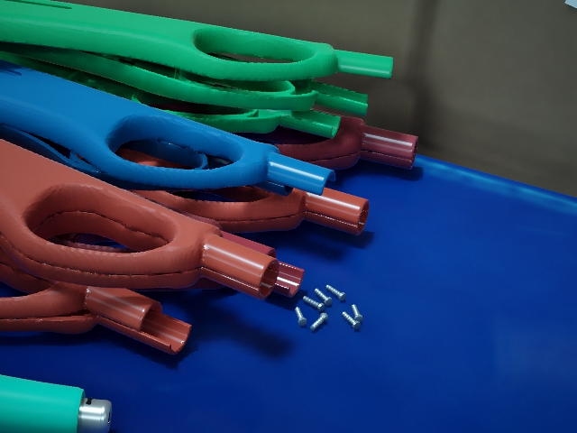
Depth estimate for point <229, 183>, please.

15.3 inches

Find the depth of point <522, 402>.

13.9 inches

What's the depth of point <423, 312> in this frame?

15.2 inches

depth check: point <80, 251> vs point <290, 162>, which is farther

Point <290, 162>

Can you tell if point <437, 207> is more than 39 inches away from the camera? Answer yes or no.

No

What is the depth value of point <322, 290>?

15.4 inches

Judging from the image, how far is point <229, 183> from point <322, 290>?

1.7 inches

